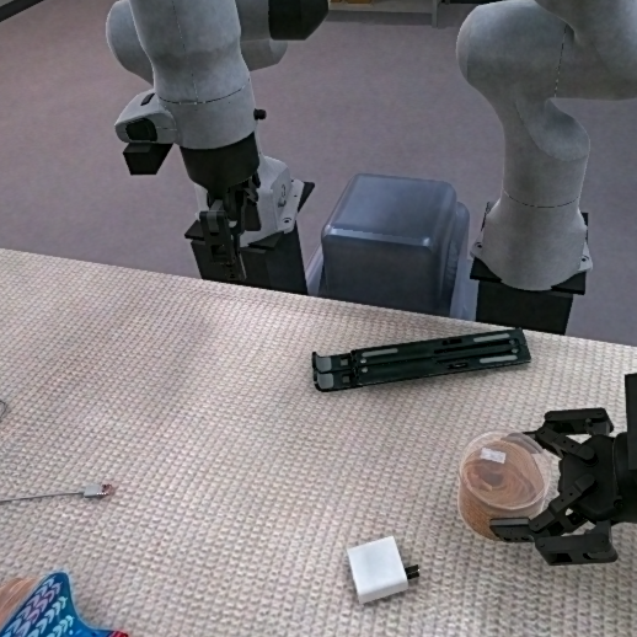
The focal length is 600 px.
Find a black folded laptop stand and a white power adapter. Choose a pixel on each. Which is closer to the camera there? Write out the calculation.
Black folded laptop stand: pixel (478, 357), depth ~ 80.4 cm
White power adapter: pixel (381, 569), depth ~ 59.2 cm
Comparison: 59.2 < 80.4
Closer to the camera: white power adapter
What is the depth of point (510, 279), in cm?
91.4
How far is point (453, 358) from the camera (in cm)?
80.5
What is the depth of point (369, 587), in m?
0.580
